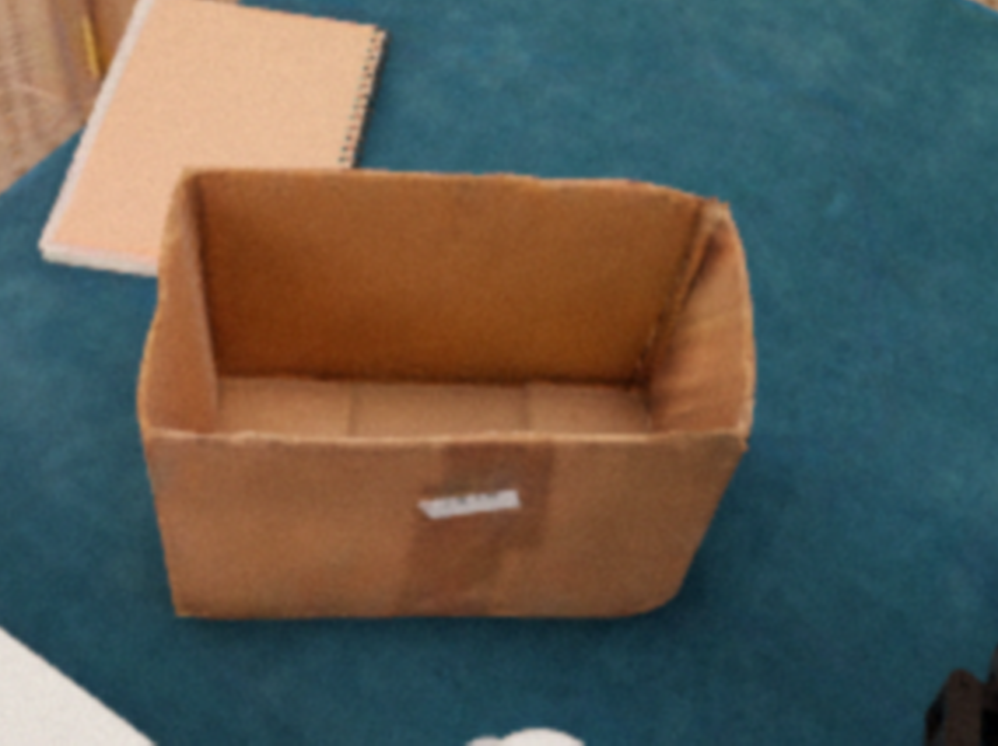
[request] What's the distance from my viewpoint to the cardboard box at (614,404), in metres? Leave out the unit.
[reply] 0.716
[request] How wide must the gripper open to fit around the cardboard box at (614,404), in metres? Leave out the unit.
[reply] 0.242
